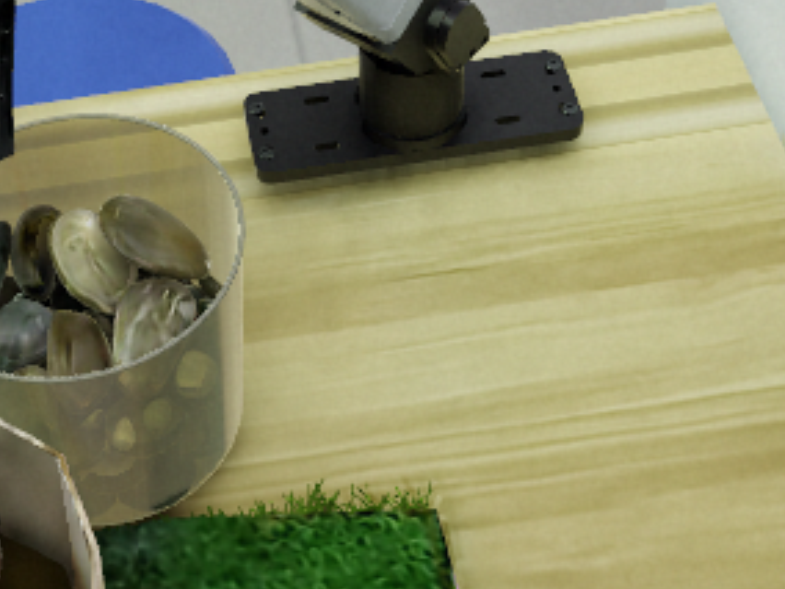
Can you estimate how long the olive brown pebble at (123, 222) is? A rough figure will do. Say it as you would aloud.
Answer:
six centimetres
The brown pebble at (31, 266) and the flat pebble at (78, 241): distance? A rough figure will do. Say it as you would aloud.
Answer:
three centimetres
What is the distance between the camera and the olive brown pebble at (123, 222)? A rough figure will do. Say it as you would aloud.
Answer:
eighty-five centimetres
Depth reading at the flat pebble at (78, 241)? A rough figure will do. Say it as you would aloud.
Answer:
eighty-five centimetres
